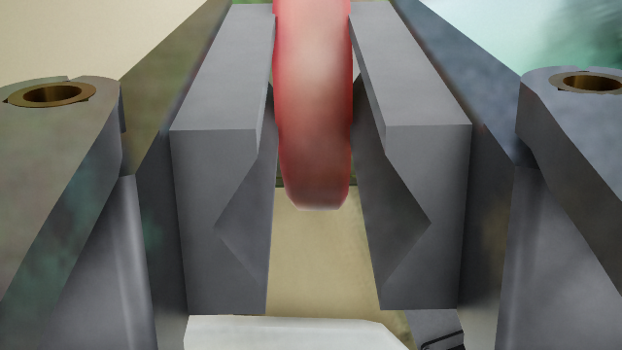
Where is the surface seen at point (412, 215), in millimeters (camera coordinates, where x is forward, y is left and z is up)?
(68, -10, -4)

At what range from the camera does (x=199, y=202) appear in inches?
2.43

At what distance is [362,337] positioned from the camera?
0.180m

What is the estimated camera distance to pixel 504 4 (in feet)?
0.983

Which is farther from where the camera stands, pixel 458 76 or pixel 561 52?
pixel 561 52

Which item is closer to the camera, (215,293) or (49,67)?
(215,293)

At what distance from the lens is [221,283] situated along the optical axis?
65mm

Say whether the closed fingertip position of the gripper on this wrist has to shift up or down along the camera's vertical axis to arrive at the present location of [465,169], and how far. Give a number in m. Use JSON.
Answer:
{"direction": "down", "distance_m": 0.019}

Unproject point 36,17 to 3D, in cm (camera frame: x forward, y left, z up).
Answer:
(17.2, 6.9, 4.0)

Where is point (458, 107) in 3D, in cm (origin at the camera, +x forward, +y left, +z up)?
(6.3, -1.4, 0.6)

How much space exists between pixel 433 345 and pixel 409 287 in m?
1.034

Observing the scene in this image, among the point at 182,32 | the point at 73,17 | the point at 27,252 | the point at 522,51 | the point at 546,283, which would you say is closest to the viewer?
the point at 27,252

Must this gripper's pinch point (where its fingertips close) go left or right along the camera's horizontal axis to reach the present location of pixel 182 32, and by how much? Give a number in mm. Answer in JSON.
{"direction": "left", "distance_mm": 17}

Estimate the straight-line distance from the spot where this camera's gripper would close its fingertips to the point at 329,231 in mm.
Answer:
76

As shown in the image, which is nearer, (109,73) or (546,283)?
(546,283)

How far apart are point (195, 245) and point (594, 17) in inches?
11.27

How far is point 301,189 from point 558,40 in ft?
0.747

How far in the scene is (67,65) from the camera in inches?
6.86

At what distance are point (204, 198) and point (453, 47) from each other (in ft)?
0.122

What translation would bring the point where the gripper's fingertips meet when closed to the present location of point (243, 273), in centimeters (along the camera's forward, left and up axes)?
(-5.2, 0.7, -2.9)

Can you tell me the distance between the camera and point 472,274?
6.0 cm

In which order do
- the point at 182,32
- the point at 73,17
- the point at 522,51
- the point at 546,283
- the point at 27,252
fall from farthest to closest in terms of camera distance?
the point at 522,51, the point at 73,17, the point at 182,32, the point at 546,283, the point at 27,252

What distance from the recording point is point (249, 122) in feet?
0.198

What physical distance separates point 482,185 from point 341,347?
0.434 feet

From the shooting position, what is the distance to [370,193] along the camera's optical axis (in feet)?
0.270

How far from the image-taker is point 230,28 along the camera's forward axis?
96 mm

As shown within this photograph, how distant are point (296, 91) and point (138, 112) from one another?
0.046 meters
